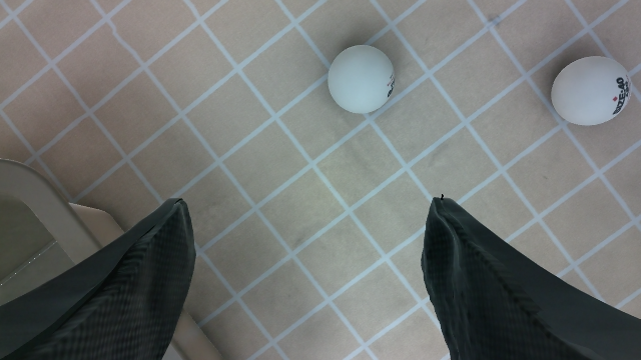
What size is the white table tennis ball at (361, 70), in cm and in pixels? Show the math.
Physical size: about 3.9 cm
Opposite edges: (361, 45), (361, 113)
Size in pixels = 113 - 45 = 68 px
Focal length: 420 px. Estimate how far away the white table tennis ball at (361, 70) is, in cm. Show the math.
Distance from the camera = focal length * physical size / size in pixels = 420 * 3.9 / 68 = 24.1 cm
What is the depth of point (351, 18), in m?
0.27
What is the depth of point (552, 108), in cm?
27.2
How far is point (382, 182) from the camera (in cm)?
27.8
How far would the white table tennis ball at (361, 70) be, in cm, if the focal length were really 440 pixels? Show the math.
Distance from the camera = focal length * physical size / size in pixels = 440 * 3.9 / 68 = 25.2 cm
